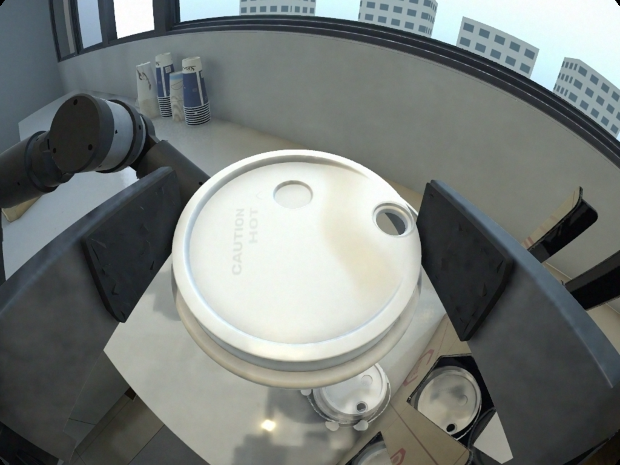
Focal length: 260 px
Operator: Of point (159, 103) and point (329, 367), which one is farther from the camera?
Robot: The more distant is point (159, 103).
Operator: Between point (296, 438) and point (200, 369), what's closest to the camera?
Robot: It looks like point (296, 438) is nearer.
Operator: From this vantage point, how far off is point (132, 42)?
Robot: Point (132, 42) sits about 791 millimeters away.
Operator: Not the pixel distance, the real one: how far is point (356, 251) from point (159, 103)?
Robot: 1028 millimeters
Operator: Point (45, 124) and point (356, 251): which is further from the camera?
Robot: Point (45, 124) is deeper.
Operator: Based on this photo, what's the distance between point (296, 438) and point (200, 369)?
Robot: I'd say 153 millimeters.
